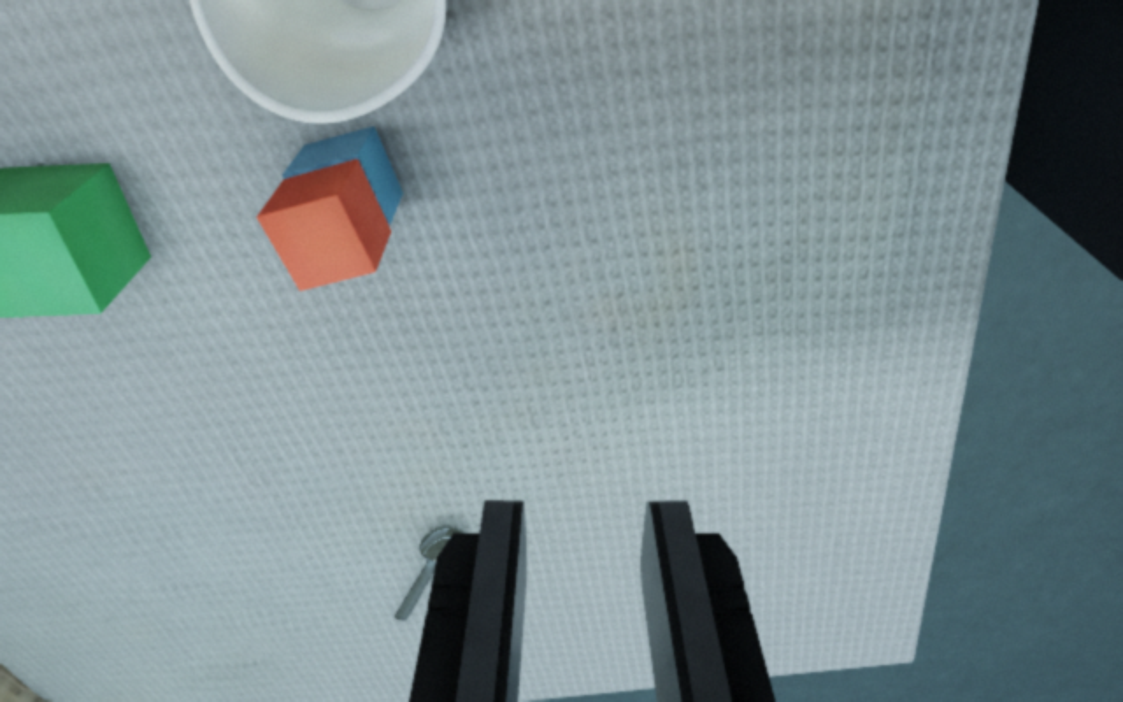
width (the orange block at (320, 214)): 4.8 cm
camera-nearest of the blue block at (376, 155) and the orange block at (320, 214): the orange block
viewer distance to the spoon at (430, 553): 50.6 cm
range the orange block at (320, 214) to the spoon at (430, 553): 30.0 cm
